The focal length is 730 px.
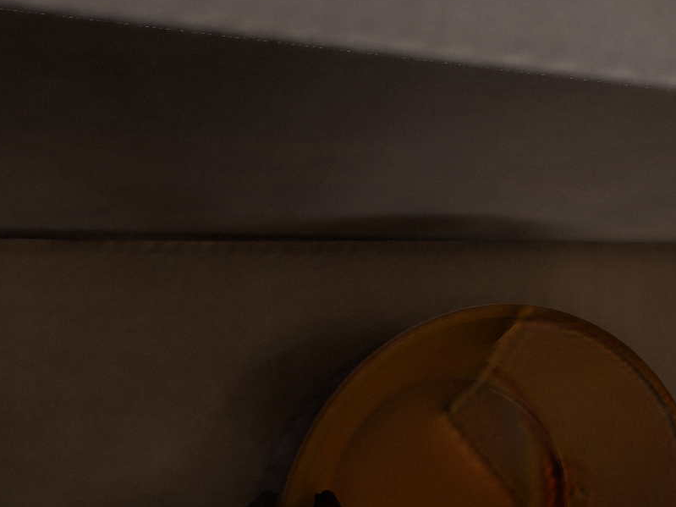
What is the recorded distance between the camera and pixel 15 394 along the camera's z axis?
13.6 cm

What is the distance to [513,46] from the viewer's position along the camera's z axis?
0.223ft

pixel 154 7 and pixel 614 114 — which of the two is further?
pixel 614 114

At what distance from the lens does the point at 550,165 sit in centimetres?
10.5

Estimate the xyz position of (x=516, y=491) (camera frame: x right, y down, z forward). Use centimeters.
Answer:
(3.6, 4.8, 14.6)

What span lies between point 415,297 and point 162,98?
10.4 cm

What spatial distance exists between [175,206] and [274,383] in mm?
48

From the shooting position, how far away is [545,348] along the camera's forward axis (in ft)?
0.432

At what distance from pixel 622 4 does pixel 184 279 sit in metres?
0.102

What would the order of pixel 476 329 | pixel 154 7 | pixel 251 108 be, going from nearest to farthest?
pixel 154 7, pixel 251 108, pixel 476 329

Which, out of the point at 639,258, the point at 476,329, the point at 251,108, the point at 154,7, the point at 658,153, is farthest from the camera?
the point at 639,258

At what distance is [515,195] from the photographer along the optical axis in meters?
0.125

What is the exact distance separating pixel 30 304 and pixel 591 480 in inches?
4.50

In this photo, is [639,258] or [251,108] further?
[639,258]

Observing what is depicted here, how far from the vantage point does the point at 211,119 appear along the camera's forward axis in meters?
0.079

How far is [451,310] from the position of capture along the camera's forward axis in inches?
6.66

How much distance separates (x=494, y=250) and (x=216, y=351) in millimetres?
71

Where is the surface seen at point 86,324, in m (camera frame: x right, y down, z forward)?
(-0.049, 0.014, 0.143)

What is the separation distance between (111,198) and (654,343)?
0.457 ft

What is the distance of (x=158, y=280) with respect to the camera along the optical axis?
0.149 metres

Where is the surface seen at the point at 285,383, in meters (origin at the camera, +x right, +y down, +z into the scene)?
(-0.011, 0.027, 0.153)

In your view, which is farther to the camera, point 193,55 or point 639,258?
point 639,258

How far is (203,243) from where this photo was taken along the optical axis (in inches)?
6.03
